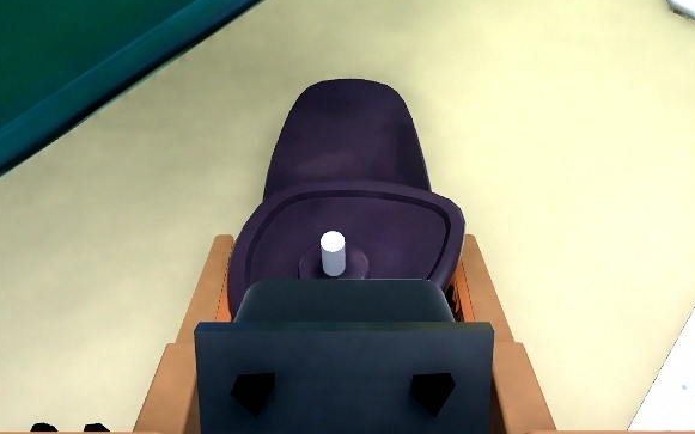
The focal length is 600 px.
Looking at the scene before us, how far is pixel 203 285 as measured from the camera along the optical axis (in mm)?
130

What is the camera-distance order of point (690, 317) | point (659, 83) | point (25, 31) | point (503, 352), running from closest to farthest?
1. point (503, 352)
2. point (690, 317)
3. point (659, 83)
4. point (25, 31)

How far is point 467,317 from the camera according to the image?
12.4 cm

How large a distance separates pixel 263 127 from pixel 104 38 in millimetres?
100

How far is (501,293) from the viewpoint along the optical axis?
0.552 ft

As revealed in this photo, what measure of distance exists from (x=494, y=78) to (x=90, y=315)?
0.503 feet

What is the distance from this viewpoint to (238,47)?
22.5 cm

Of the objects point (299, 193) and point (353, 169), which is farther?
point (353, 169)

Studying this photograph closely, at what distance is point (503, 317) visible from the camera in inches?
4.84

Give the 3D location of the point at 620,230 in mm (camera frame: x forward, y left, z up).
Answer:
(180, -81, -4)

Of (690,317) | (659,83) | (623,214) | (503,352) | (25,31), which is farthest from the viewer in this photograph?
(25,31)

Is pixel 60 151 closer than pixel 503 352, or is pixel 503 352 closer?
pixel 503 352

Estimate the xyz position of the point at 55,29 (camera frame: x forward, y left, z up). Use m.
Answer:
(0.256, 0.124, 0.080)

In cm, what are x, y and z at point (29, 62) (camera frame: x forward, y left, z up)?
(24.5, 13.0, 6.3)

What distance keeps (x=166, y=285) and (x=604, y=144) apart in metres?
0.145

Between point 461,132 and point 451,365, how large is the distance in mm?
155

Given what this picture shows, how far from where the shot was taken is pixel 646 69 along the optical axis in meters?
0.218

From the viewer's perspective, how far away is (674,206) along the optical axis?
18.4 cm

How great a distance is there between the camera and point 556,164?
0.635ft

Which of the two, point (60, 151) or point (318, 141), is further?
point (60, 151)

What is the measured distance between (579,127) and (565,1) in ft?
0.220

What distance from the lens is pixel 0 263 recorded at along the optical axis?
174 millimetres

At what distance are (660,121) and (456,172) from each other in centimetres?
7.4
